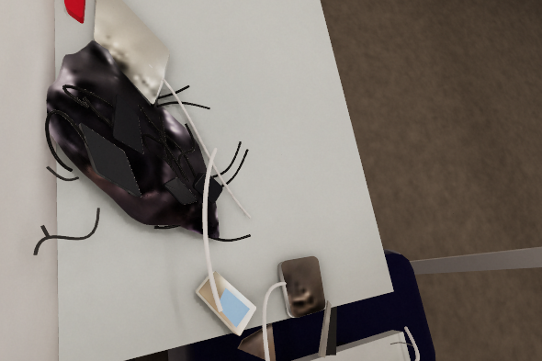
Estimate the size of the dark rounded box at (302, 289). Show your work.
Actual size ≈ 6.6 cm
Edge pixels: (296, 258), (308, 315)
Size in pixels = √((308 − 296)² + (315 − 258)²) = 58 px
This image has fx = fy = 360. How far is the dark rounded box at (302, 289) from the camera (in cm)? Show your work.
Depth = focal length × actual size / size in pixels = 360 × 6.6 / 58 = 41.0 cm
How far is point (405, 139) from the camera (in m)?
1.58
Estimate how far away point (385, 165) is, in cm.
149.9
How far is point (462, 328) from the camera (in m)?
1.38
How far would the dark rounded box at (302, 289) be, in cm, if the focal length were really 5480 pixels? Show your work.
Depth = focal length × actual size / size in pixels = 5480 × 6.6 / 58 = 623.6 cm
